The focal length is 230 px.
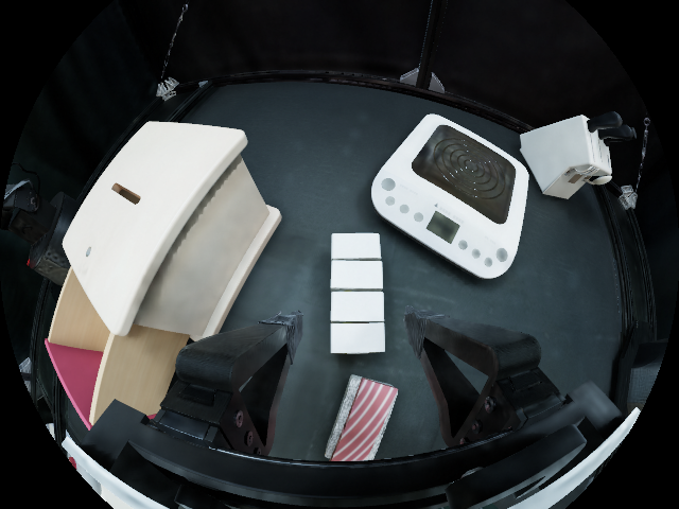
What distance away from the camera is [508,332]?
63mm

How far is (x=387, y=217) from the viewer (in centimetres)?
20.2

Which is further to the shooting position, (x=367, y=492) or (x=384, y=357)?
(x=384, y=357)

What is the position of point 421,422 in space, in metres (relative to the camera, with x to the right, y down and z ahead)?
(0.070, 0.142, 0.155)

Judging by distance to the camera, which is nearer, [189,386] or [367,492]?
[367,492]

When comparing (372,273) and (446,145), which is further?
(446,145)

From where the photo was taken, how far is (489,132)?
11.56 inches

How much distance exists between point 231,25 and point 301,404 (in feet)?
1.889

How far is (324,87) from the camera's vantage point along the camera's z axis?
13.14 inches

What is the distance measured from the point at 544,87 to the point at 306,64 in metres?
0.431

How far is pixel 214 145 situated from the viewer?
125 mm

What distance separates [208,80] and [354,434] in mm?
640

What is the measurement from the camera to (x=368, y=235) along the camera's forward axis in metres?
0.179

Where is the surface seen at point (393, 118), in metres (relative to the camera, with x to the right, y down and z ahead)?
(0.078, -0.198, 0.295)

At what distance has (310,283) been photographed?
20.4 centimetres

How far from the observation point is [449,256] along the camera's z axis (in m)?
0.188

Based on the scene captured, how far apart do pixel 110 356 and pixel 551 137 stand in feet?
1.656
